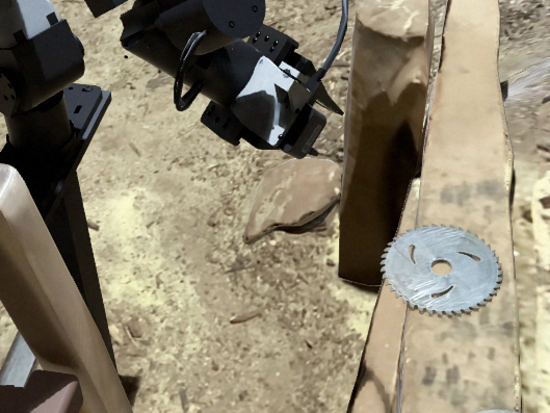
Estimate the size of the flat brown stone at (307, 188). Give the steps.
Real span ≈ 15.8 cm
Opposite edges: (250, 208), (340, 177)
Span in pixels = sqrt((340 - 250)^2 + (208 - 177)^2) = 95 px
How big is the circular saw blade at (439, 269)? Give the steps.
Real span ≈ 11.0 cm
Opposite edges: (380, 269), (498, 269)
Span in pixels = 498 - 380 = 118 px
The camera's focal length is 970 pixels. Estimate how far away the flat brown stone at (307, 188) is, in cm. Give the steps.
Depth = focal length * real span / span in pixels = 970 * 15.8 / 95 = 161.3 cm
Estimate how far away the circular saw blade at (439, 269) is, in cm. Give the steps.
Depth = focal length * real span / span in pixels = 970 * 11.0 / 118 = 90.4 cm
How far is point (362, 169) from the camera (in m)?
1.317
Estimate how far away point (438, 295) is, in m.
0.887
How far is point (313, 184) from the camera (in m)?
1.517
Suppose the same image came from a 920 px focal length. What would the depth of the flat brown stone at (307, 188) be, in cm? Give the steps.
Depth = focal length * real span / span in pixels = 920 * 15.8 / 95 = 153.0 cm
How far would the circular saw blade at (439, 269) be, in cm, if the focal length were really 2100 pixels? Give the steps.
Depth = focal length * real span / span in pixels = 2100 * 11.0 / 118 = 195.8 cm
